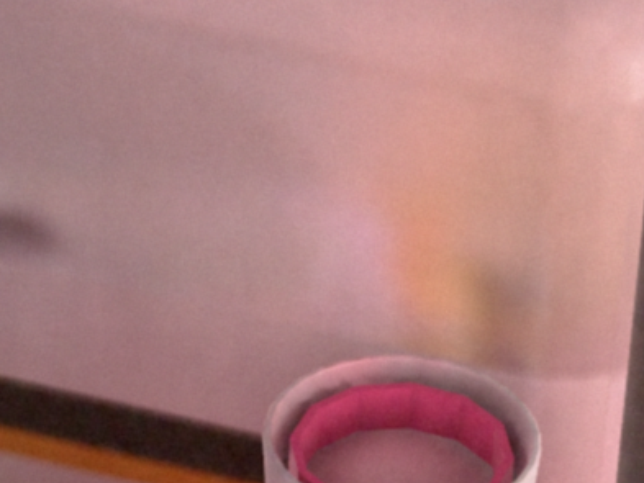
The distance from the camera to the spot at x=535, y=123 comes out to 55.0 centimeters.
The estimated depth of the spot at x=318, y=346 from the camera is 58.7 centimeters.
The camera sees the spot at x=184, y=395 at a depth of 60.2 centimeters.
The range from the camera to the spot at x=249, y=36 is 55.9 centimeters.
The spot at x=7, y=344 is at a depth of 60.9 centimeters.
The range from the camera to the spot at x=294, y=161 is 56.9 centimeters.
distance from the spot at x=318, y=346 to the spot at x=330, y=7 is roughly 6.4 centimeters
